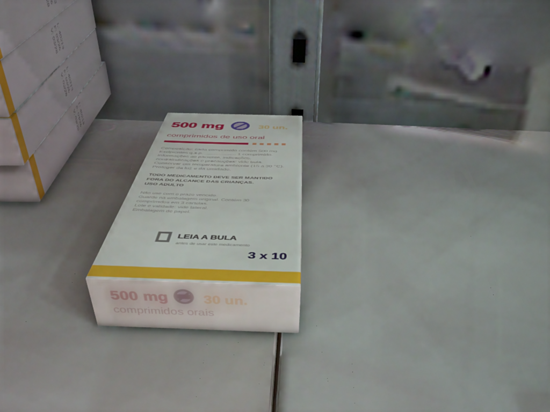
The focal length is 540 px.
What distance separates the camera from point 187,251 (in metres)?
0.186

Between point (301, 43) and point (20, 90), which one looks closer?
point (20, 90)

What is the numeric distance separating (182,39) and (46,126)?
111 millimetres

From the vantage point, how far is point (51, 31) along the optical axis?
0.263m

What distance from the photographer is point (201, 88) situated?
13.68 inches

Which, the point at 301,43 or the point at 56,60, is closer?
the point at 56,60

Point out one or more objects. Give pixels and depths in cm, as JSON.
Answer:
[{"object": "white medicine box", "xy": [55, 95], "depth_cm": 26.6}]

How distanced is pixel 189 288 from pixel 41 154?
0.400 feet

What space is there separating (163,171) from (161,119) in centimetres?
14.3

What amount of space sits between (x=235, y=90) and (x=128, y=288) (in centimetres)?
19.9

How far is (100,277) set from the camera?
17.5cm

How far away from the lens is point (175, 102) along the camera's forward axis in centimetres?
35.5

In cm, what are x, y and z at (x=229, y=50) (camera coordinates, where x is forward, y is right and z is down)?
(33.2, -2.8, -9.6)

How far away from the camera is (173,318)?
0.600 ft

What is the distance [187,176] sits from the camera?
227 mm

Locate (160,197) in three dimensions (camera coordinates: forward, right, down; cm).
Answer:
(21.4, -4.5, -0.3)

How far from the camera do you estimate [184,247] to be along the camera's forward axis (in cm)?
18.8

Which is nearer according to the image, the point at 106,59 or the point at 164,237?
the point at 164,237
